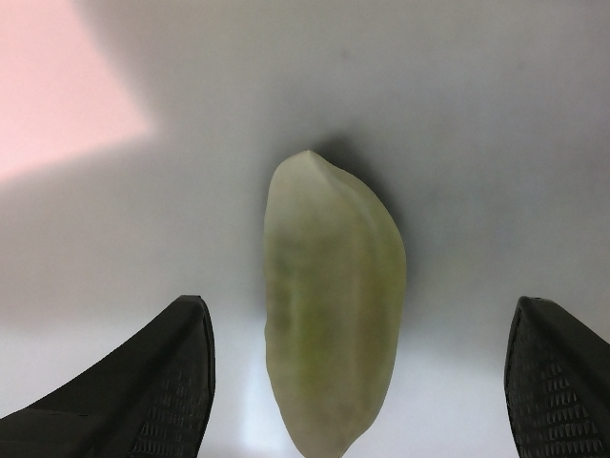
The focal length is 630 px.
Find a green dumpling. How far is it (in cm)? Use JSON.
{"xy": [335, 388], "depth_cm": 12.3}
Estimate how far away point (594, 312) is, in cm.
15.6
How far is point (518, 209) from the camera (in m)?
0.14
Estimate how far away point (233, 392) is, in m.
0.16
